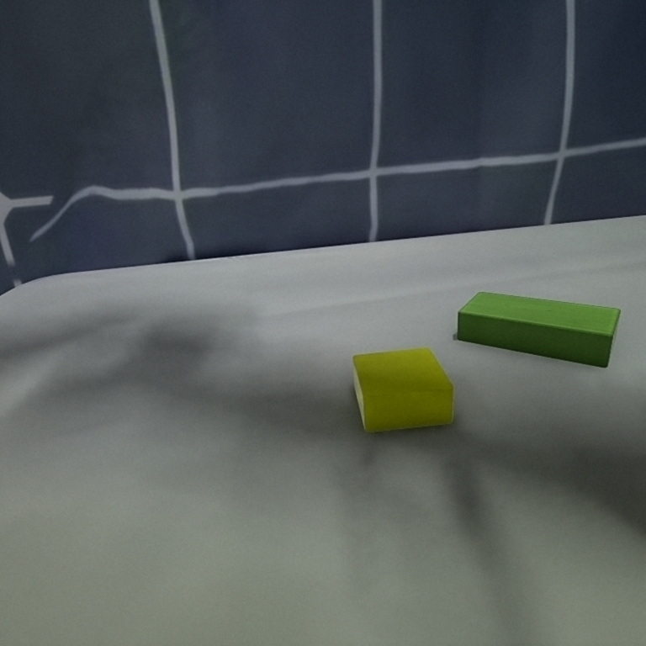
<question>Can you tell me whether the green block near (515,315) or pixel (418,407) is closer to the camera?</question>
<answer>pixel (418,407)</answer>
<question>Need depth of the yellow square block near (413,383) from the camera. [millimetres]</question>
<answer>149</answer>
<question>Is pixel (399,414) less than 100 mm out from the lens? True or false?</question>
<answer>false</answer>
